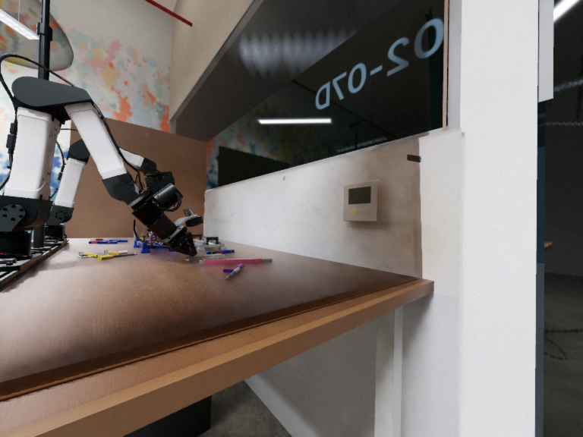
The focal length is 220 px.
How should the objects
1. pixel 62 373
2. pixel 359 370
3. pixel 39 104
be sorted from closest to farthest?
pixel 62 373, pixel 39 104, pixel 359 370

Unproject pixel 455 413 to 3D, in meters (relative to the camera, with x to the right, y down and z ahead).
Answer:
(0.366, 0.436, 0.499)

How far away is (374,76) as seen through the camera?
0.74 m

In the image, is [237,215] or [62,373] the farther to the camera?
[237,215]

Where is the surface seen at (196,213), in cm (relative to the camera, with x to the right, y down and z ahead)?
(-74.6, -3.9, 176.6)

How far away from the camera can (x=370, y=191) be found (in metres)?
0.66

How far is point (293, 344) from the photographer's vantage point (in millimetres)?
259

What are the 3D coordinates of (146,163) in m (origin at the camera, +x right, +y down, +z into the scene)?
(-0.703, -0.266, 1.083)

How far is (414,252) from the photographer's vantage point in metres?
0.58

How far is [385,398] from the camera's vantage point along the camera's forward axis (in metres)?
0.53

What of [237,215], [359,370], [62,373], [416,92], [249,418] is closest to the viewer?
[62,373]

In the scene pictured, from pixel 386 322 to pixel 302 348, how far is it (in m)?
0.35

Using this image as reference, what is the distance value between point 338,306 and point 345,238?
1.354ft

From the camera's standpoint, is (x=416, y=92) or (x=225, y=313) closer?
(x=225, y=313)

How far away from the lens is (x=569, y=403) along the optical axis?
41.3cm

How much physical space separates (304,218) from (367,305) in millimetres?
558

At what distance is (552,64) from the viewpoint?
0.44 m

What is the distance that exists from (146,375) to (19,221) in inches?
21.89

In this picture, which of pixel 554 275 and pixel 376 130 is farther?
pixel 376 130

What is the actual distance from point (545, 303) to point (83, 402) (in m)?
0.70

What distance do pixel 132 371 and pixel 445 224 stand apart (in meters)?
0.61

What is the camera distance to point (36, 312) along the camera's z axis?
0.974 ft

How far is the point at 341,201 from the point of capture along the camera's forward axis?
0.76 meters
